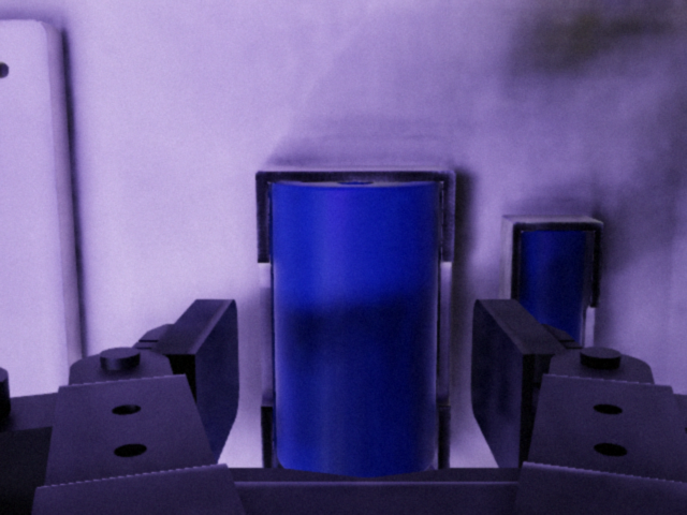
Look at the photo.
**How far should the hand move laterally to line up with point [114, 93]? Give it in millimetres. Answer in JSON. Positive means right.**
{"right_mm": -52}

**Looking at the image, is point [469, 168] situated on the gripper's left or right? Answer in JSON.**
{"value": "right"}

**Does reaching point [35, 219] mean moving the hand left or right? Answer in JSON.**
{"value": "left"}

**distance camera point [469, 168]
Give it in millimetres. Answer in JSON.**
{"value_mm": 171}

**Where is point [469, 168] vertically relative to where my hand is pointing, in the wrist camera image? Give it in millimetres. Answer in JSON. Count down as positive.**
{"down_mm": -32}

